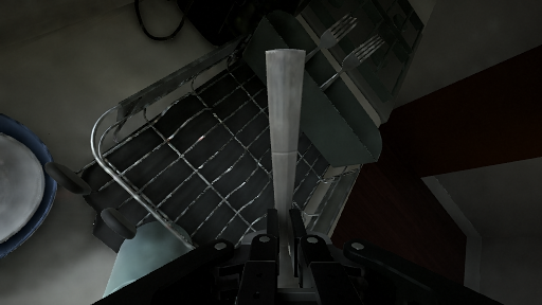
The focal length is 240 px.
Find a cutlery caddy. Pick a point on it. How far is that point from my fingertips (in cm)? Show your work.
Where the fingertips would meet: pixel (283, 223), depth ≈ 15.3 cm
Cutlery caddy: pixel (332, 125), depth ≈ 42.6 cm
Forward = object depth − fingertip depth = 42.6 − 15.3 = 27.3 cm
Right of the fingertips ≈ 10.4 cm
Down from the fingertips ≈ -9.5 cm
Distance = √(forward² + right² + down²) = √(27.3² + 10.4² + (-9.5)²) = 30.7 cm
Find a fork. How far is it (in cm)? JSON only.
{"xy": [347, 61], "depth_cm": 42.0}
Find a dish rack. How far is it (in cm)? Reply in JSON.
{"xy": [131, 109], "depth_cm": 28.6}
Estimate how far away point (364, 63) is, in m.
0.730
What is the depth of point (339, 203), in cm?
40.8
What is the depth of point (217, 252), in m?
0.096
